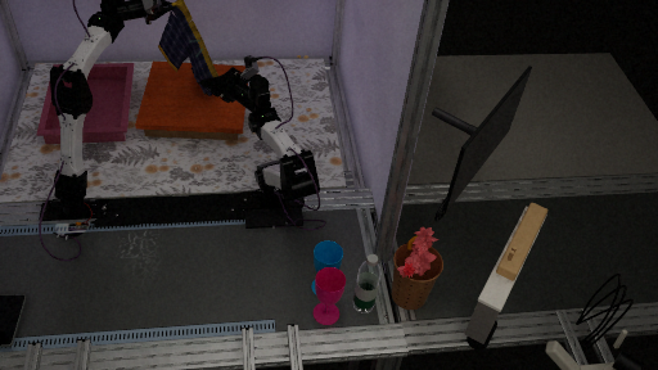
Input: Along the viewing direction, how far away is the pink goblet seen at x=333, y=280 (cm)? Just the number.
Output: 180
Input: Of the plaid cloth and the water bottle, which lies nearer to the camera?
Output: water bottle
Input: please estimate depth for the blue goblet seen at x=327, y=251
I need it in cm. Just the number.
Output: 185
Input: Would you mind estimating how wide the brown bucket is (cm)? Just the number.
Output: 14
